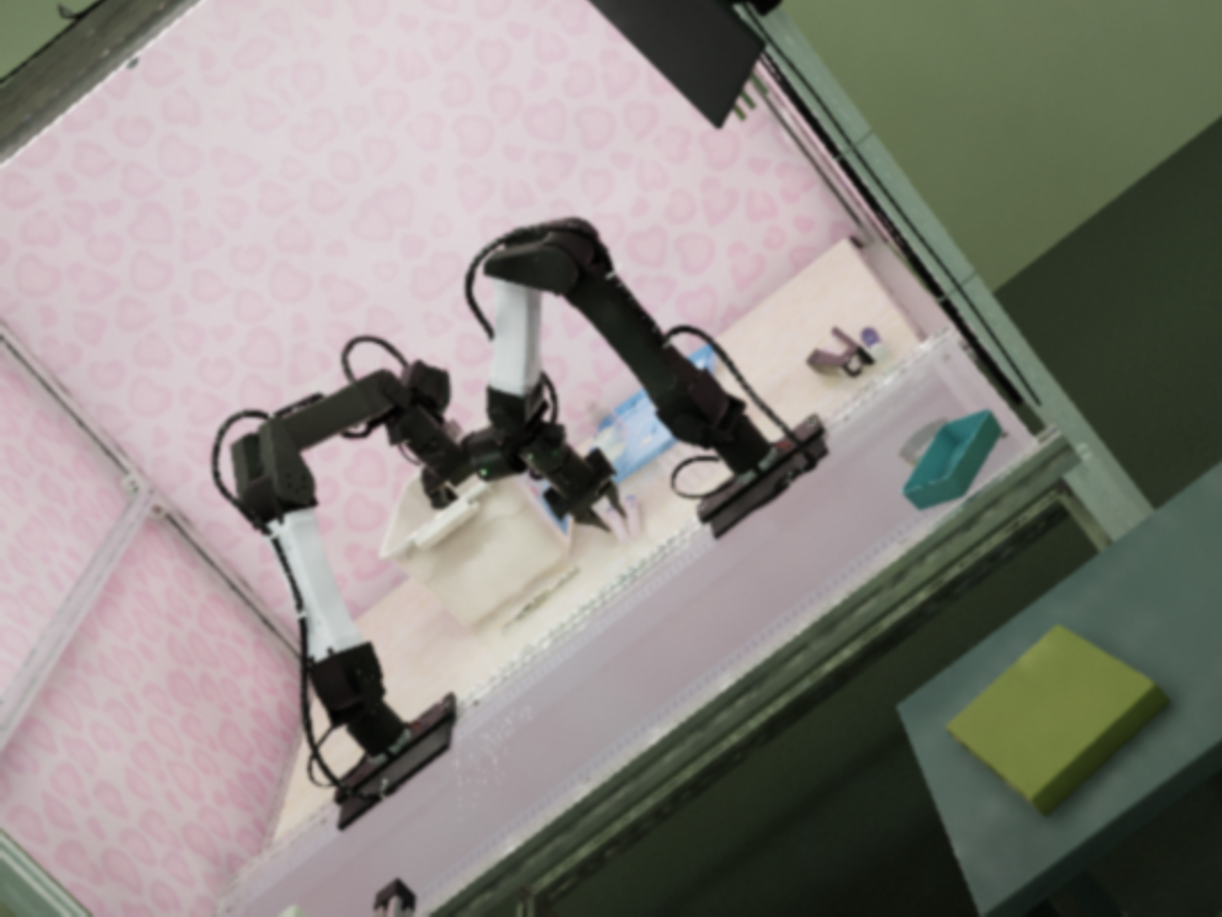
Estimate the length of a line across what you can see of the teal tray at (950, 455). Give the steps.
True size ≈ 13.6 cm
Edges: (920, 511), (986, 408)
Size in the image = √((986 − 920)² + (511 − 408)²) = 122 px
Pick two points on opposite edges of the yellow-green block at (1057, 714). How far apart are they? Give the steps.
True size ≈ 15.2 cm
Edges: (993, 774), (1116, 660)
Size in the image = √((1116 − 993)² + (774 − 660)²) = 168 px
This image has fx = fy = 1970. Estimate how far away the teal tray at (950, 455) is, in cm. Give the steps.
Distance from the camera = focal length × true size ÷ size in the image = 1970 × 13.6 ÷ 122 = 219.6 cm
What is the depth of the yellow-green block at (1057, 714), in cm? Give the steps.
Distance from the camera = focal length × true size ÷ size in the image = 1970 × 15.2 ÷ 168 = 178.2 cm
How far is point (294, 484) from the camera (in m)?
2.586
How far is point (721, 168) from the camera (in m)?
3.236
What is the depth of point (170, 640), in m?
3.037
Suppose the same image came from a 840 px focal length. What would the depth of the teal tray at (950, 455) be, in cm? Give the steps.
Distance from the camera = focal length × true size ÷ size in the image = 840 × 13.6 ÷ 122 = 93.6 cm
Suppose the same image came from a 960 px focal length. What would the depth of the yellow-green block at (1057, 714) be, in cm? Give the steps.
Distance from the camera = focal length × true size ÷ size in the image = 960 × 15.2 ÷ 168 = 86.9 cm
